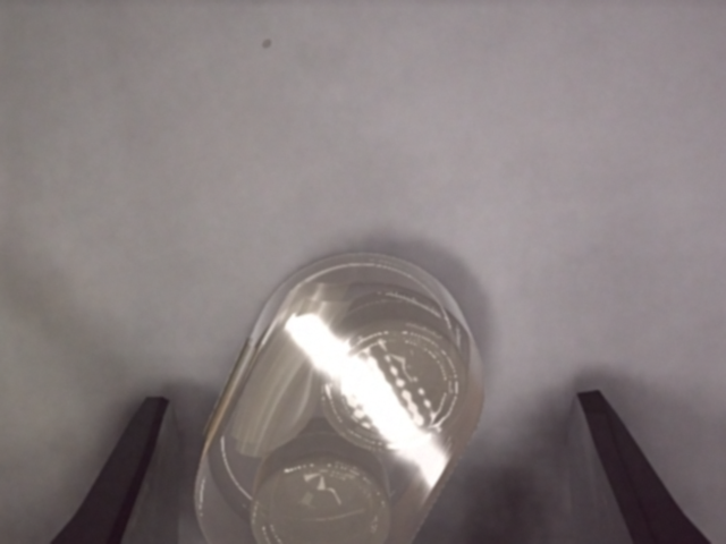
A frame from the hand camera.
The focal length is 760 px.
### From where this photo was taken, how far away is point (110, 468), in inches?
4.8 inches

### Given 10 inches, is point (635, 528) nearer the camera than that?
Yes

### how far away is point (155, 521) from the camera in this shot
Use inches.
5.0 inches

